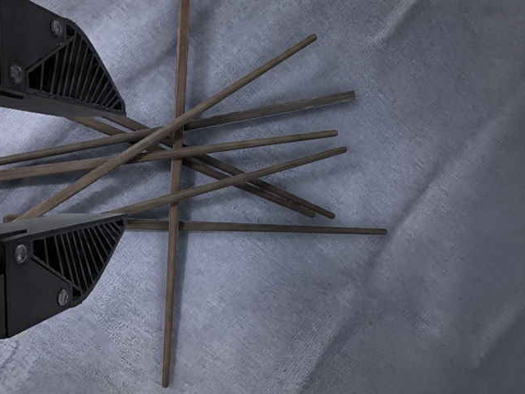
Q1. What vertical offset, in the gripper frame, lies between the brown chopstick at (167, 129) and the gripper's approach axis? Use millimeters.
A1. 27 up

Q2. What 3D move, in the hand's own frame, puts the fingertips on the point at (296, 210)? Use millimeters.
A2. 58 right, 25 down, 170 forward

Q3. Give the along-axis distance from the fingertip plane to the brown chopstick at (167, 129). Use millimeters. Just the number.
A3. 113

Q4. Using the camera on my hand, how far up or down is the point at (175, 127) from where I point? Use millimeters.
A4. 28 up

